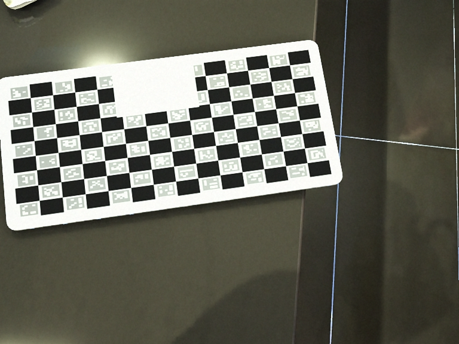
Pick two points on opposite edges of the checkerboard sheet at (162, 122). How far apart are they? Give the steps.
Real span ≈ 12.8 cm
Opposite edges: (154, 59), (175, 207)
Span in pixels = √((175 − 154)² + (207 − 59)²) = 149 px
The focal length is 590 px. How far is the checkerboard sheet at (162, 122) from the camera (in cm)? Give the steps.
Distance = focal length × real span ÷ span in pixels = 590 × 12.8 ÷ 149 = 50.7 cm
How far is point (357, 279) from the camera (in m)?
1.386
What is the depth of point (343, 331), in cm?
134.6
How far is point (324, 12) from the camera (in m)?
1.617
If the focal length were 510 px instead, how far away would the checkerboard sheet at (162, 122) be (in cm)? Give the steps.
Distance = focal length × real span ÷ span in pixels = 510 × 12.8 ÷ 149 = 43.8 cm
